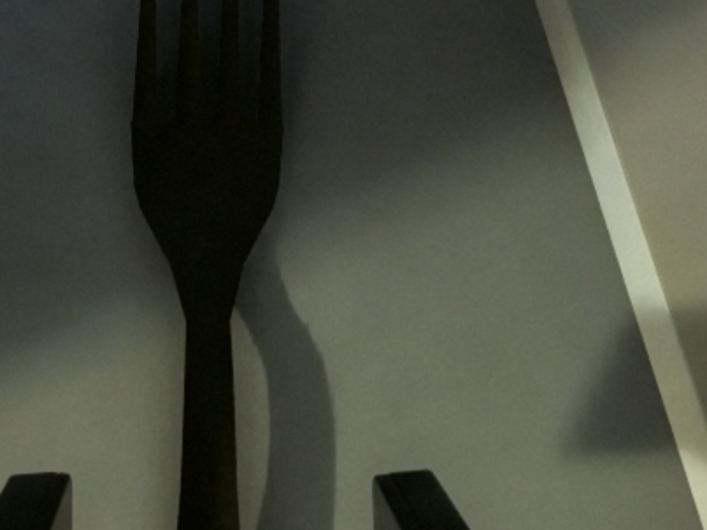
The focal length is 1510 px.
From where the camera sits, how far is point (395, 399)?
24.5 centimetres

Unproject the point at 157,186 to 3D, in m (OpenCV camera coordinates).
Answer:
(-0.033, -0.013, 0.250)

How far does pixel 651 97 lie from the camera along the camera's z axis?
0.259 metres

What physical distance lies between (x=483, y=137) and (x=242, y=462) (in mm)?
72

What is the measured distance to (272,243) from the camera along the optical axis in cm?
25.2

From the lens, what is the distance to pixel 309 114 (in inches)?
10.33

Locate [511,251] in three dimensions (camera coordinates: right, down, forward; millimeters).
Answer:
(26, -2, 258)

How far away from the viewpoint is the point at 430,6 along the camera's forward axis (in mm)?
274

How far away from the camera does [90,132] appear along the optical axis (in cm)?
25.5

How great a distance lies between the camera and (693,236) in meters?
0.250

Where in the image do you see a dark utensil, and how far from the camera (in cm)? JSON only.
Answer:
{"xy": [227, 186], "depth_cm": 25.2}

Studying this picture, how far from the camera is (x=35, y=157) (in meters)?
0.252
